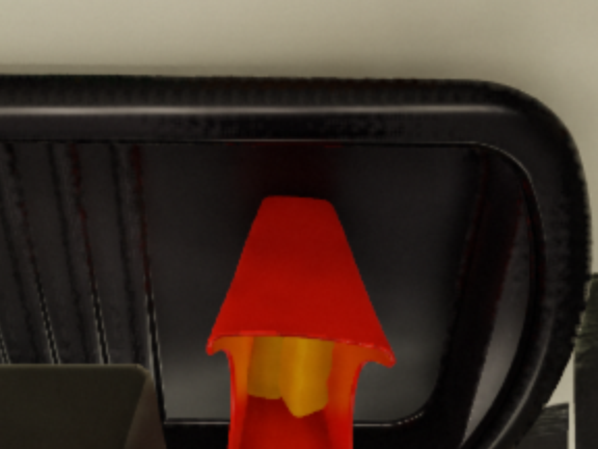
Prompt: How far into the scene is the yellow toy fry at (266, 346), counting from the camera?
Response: Its depth is about 174 millimetres.

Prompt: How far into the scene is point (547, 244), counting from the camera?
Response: Its depth is about 157 millimetres.

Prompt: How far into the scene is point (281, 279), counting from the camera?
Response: Its depth is about 137 millimetres.

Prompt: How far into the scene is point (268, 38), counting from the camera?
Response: Its depth is about 160 millimetres.

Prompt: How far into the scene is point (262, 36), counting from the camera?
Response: Its depth is about 159 millimetres.

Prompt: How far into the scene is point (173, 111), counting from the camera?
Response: Its depth is about 135 millimetres.

